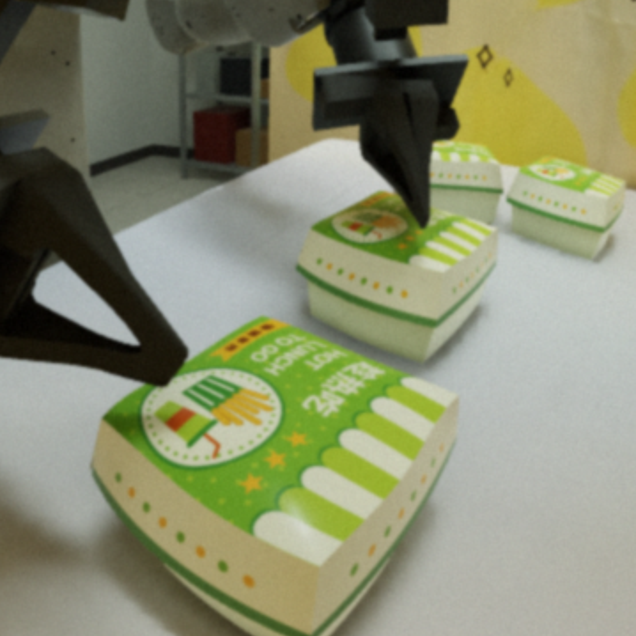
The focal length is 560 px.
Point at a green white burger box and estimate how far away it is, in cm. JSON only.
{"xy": [427, 289], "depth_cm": 32.9}
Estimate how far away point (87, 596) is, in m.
0.190
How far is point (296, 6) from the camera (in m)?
0.407
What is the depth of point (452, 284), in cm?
33.6
